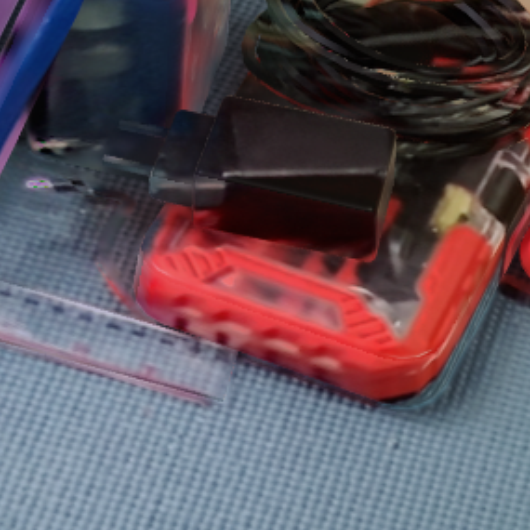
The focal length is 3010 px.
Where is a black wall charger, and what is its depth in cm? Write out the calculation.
Pixel: (289, 194)
Endpoints: (160, 149), (390, 197)
Apparent span = √((390 − 160)² + (197 − 149)²) = 235 px
Physical span ≈ 8.1 cm
Depth = focal length × physical span / apparent span = 3010 × 8.1 / 235 = 103.7 cm
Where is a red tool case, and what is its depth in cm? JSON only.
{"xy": [185, 281], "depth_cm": 102.4}
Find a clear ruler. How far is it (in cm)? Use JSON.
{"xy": [45, 328], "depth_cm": 103.3}
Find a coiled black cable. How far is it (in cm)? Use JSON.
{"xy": [465, 34], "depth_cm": 110.2}
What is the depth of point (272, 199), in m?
1.02
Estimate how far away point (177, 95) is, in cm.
106.1
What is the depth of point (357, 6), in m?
1.09
